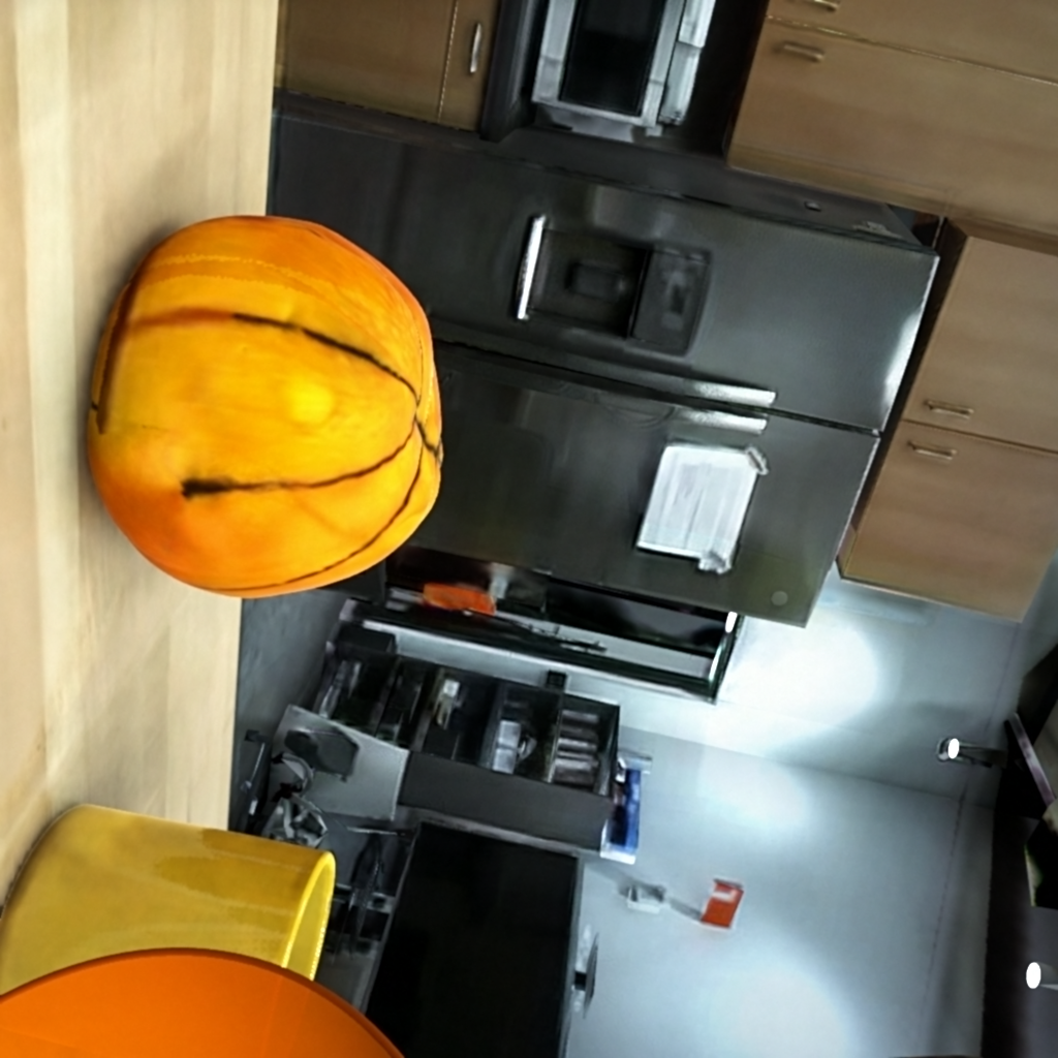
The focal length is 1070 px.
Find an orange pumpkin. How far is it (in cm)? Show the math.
Location: (327, 467)
Opposite edges: (265, 216), (265, 596)
Size in pixels = 596 - 216 = 380 px
True size ≈ 12.8 cm
Distance from the camera = focal length · true size / size in pixels = 1070 · 12.8 / 380 = 36.0 cm
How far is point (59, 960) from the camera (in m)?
0.365
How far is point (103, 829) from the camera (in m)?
0.395
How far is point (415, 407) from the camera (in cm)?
36.4
